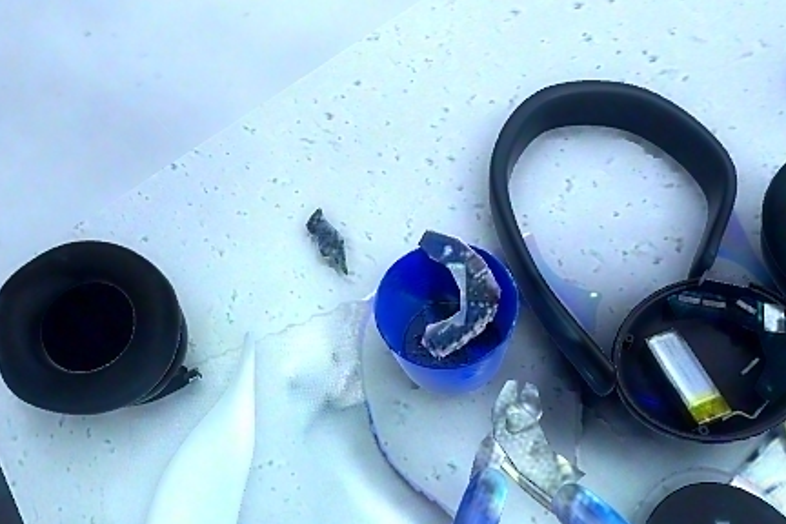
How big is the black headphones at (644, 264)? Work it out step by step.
Physical size: about 21.6 cm
Opposite edges: (560, 83), (728, 443)
Size in pixels = sqrt((728 - 560)^2 + (443 - 83)^2) = 397 px
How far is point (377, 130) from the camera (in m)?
0.38
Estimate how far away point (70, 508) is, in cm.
28.6
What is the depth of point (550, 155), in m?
0.35
